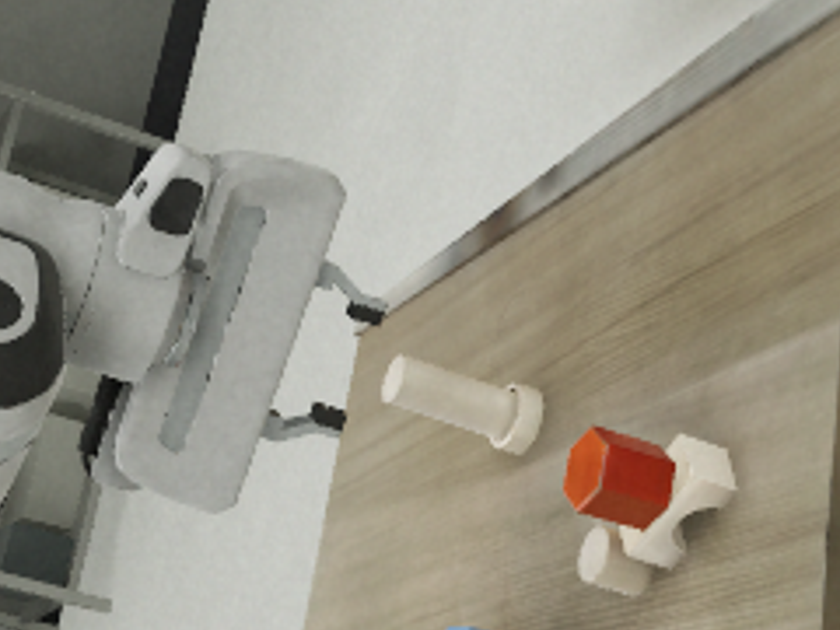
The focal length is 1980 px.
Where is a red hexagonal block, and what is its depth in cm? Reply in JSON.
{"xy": [631, 498], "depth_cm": 93.3}
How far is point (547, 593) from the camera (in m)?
1.088
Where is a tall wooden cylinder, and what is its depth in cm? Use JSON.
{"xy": [407, 376], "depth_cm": 113.6}
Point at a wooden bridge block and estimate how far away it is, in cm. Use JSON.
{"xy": [694, 470], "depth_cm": 93.7}
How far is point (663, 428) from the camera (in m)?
1.028
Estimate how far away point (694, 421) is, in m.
1.001
